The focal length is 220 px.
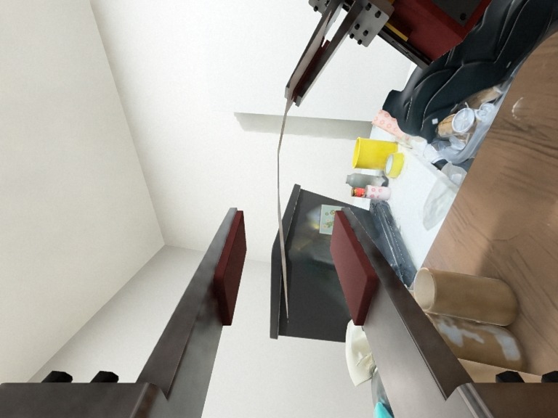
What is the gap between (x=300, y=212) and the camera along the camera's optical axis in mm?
829

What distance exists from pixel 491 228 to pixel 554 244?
0.090m

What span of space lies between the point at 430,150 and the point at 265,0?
3.756 ft

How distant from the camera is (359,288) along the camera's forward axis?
0.070 metres

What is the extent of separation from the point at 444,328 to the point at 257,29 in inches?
59.98

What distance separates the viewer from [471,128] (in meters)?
0.574

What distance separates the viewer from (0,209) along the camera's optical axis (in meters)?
1.260

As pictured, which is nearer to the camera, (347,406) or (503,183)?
(503,183)

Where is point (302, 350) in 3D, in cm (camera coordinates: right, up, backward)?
(18.9, -113.2, -173.7)

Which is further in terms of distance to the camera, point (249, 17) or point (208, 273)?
point (249, 17)

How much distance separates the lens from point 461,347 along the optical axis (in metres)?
0.268

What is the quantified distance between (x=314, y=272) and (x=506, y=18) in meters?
0.750

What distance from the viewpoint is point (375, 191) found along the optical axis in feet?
3.125

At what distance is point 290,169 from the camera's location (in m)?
1.908

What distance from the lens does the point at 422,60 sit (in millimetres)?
172

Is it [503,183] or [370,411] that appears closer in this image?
[503,183]

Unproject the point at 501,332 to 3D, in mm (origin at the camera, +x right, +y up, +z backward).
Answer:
(286, -159, -278)
